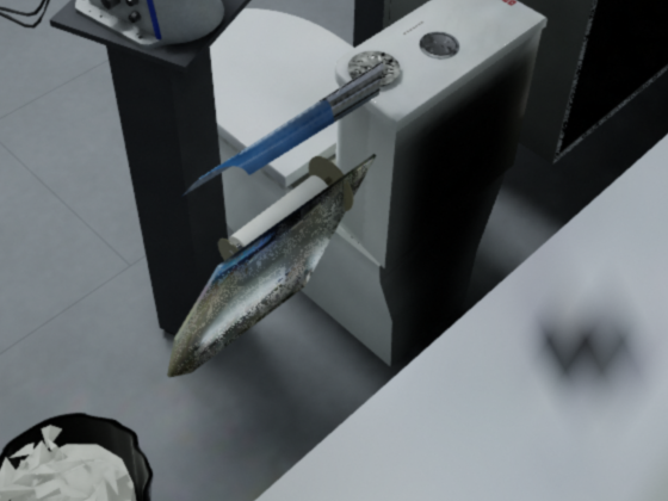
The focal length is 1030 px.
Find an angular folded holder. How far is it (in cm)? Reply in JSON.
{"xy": [217, 317], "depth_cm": 144.9}
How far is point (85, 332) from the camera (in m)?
2.146
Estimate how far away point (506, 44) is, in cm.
167.1
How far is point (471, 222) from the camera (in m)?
2.017
